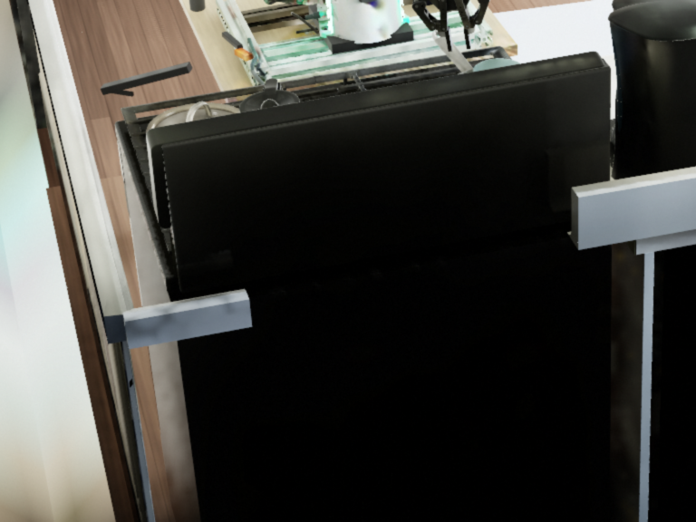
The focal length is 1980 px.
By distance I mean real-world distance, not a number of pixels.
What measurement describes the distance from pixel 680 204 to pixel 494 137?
12.91 inches

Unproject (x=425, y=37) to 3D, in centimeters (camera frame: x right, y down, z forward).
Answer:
(15.7, -45.3, 401.5)

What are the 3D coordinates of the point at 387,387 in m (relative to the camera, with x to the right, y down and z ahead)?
(0.068, 0.218, 3.418)

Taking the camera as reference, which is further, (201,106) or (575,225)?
(201,106)

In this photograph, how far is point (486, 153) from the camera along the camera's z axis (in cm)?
322.8

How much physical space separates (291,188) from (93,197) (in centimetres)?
45.1

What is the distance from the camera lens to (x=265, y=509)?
348.7cm

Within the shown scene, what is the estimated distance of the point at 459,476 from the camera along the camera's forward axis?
11.673 feet

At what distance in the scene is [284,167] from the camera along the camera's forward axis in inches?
123.92

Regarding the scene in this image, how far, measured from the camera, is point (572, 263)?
11.094ft

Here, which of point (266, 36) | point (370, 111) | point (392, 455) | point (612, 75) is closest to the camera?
point (370, 111)

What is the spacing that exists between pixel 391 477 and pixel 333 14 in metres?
0.99

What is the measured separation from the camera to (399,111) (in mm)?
3148

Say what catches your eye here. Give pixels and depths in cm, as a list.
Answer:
- stove grate (363,72): 378.3 cm

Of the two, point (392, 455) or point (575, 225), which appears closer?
point (575, 225)

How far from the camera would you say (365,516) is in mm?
3551

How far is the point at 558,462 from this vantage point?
359.9cm

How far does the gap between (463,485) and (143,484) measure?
607 millimetres
